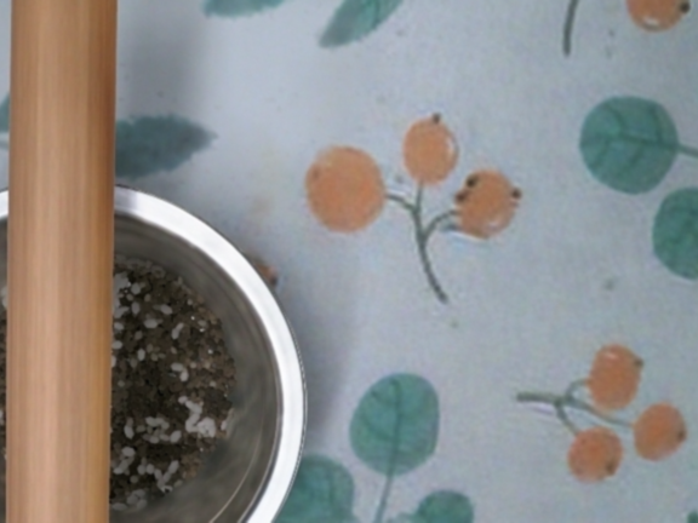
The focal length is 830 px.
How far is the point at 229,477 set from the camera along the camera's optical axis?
10.34 inches

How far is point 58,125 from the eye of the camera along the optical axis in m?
0.209

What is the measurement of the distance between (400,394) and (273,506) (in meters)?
0.066

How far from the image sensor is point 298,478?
0.292 m

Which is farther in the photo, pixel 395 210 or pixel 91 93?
pixel 395 210

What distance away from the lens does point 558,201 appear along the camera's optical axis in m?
0.290

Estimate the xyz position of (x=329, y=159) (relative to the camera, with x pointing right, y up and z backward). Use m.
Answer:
(-0.007, 0.035, -0.283)

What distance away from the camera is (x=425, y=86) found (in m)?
0.283

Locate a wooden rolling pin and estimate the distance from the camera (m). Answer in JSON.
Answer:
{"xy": [73, 34], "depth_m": 0.208}

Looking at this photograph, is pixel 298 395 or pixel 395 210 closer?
pixel 298 395

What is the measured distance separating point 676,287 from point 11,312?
21.8 cm

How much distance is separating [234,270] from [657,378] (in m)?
0.159

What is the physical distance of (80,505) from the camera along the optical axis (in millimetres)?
220

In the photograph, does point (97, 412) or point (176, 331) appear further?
point (176, 331)

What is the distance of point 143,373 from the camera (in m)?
0.282

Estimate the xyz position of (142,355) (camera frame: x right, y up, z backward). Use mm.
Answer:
(-70, -32, -280)

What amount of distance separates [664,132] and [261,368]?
161mm

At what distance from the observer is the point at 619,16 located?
285 mm
